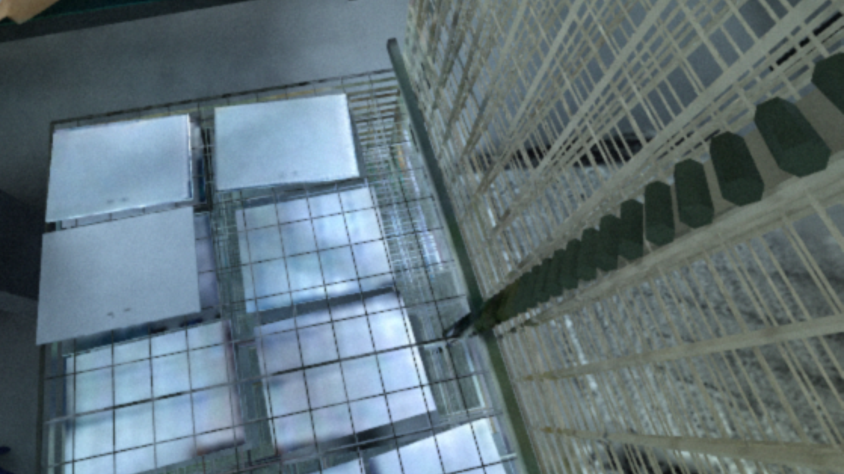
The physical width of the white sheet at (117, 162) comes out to 9.3 inches.
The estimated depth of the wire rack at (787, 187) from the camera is 7.7 inches.
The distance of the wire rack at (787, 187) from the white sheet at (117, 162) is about 32.8 inches.
